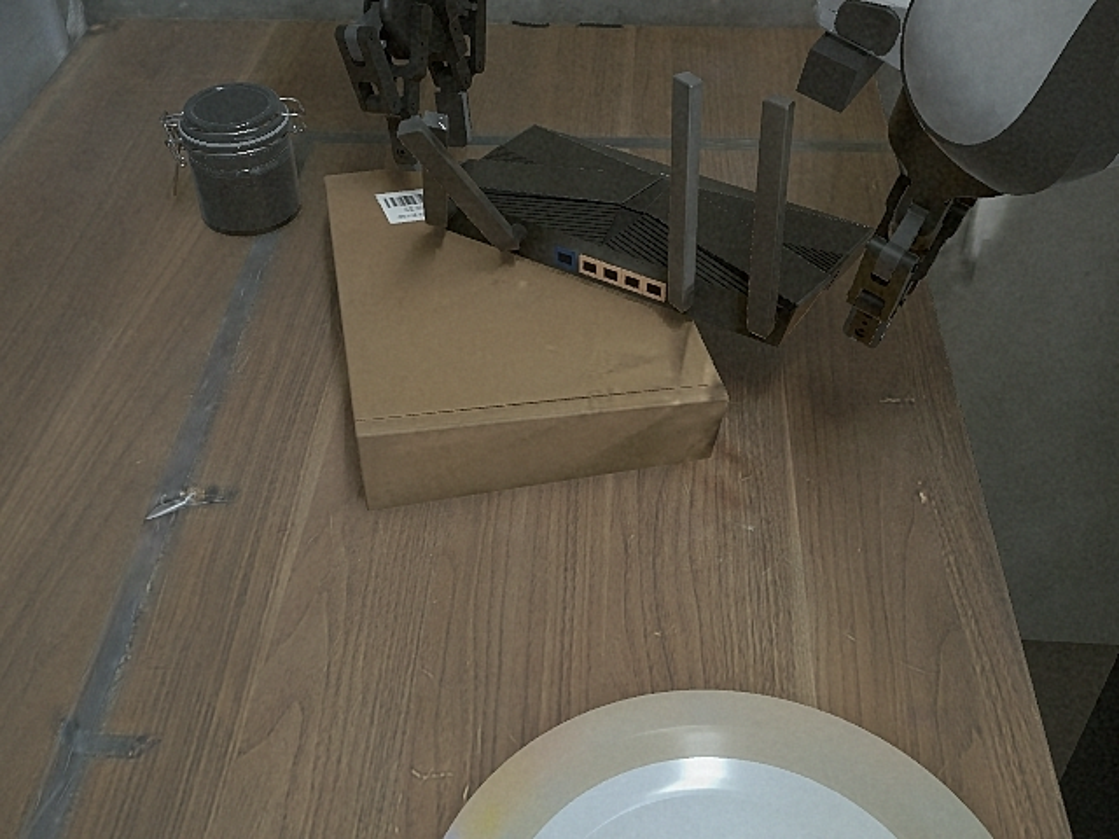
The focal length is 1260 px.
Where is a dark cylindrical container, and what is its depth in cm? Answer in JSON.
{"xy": [243, 147], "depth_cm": 88.9}
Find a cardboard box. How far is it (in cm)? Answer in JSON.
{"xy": [464, 390], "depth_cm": 71.8}
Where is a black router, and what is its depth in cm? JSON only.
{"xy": [628, 243], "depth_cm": 76.8}
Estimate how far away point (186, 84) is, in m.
1.122
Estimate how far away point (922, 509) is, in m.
0.724
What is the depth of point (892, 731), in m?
0.613
